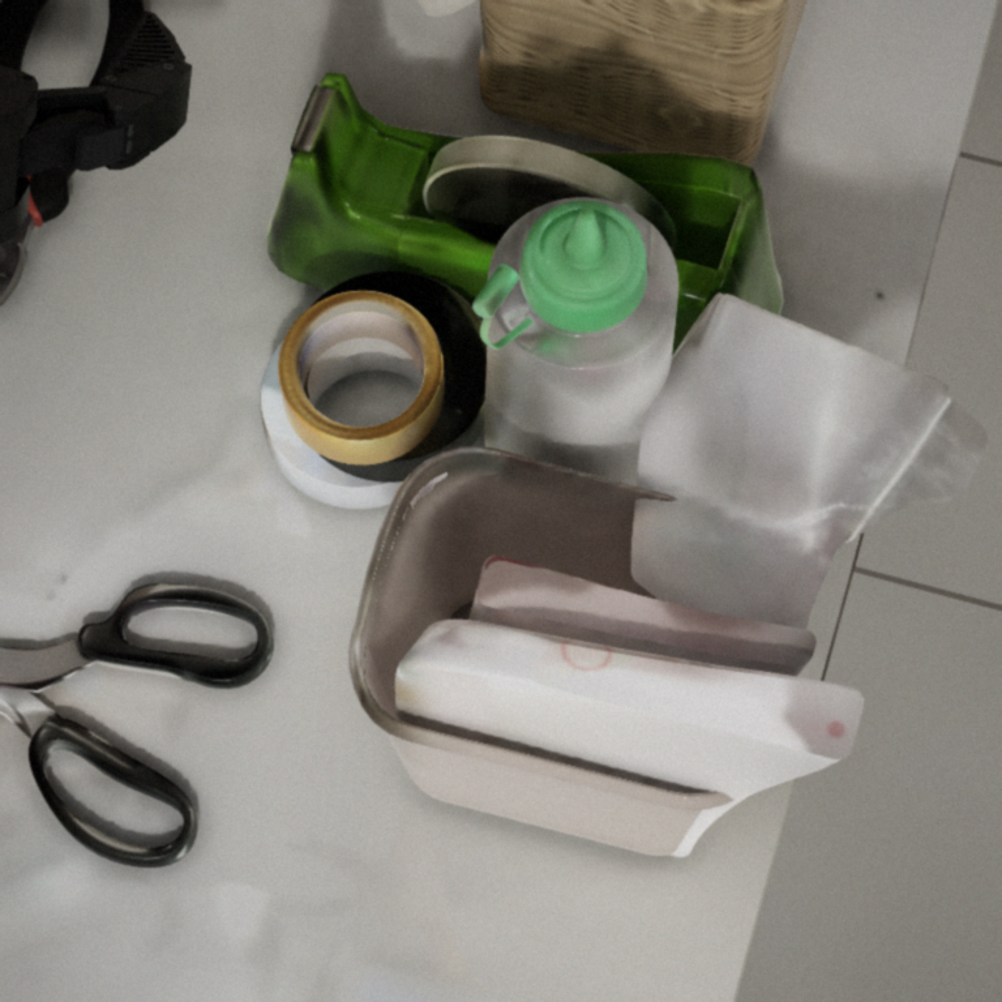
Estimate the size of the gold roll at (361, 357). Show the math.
Actual size ≈ 6.9 cm
Edge pixels: (361, 291), (361, 464)
Size in the image = 464 - 291 = 173 px
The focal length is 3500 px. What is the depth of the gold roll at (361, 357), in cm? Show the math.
Depth = focal length × actual size / size in the image = 3500 × 6.9 / 173 = 139.6 cm
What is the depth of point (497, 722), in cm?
124.8
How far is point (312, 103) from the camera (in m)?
1.394
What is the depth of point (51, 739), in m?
1.386
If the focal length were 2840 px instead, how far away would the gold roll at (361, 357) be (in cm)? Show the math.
Depth = focal length × actual size / size in the image = 2840 × 6.9 / 173 = 113.3 cm
